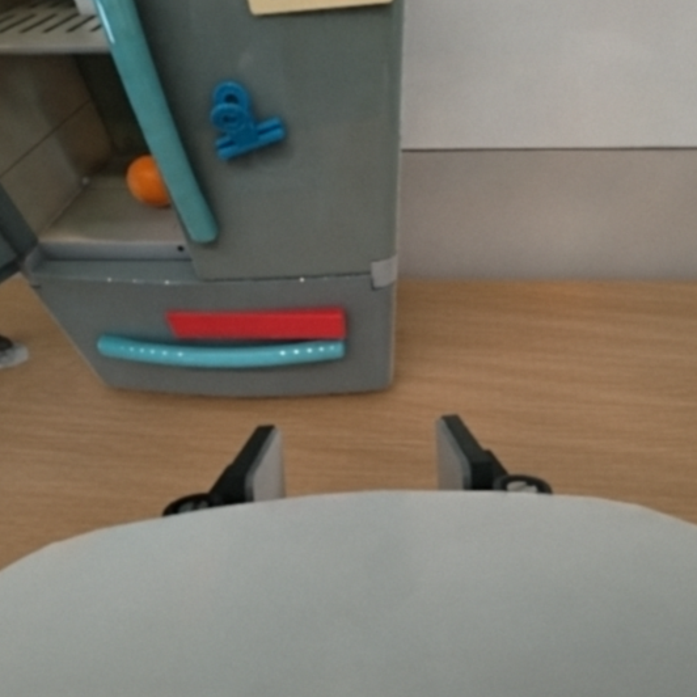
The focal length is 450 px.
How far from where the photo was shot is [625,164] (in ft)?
1.850

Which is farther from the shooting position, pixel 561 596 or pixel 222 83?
pixel 222 83

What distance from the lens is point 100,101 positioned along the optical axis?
20.36 inches

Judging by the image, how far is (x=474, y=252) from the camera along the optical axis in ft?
2.261

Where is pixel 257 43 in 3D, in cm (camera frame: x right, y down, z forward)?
(-5.6, -19.0, 26.9)

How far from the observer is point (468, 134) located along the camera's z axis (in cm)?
54.8

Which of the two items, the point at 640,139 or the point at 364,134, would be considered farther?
the point at 640,139

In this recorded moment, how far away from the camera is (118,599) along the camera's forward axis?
0.048 metres

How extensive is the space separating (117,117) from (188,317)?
28.2 centimetres

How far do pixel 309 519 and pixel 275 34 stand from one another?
0.299m

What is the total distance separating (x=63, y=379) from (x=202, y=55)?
49.8 cm

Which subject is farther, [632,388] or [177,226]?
[632,388]

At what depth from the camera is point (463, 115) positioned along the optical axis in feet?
1.742

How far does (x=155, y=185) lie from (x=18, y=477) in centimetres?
36.4

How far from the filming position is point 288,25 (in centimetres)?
26.2

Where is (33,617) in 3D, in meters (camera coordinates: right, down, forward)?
(-0.031, 0.027, 0.048)

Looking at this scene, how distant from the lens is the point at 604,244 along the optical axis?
66.2 centimetres
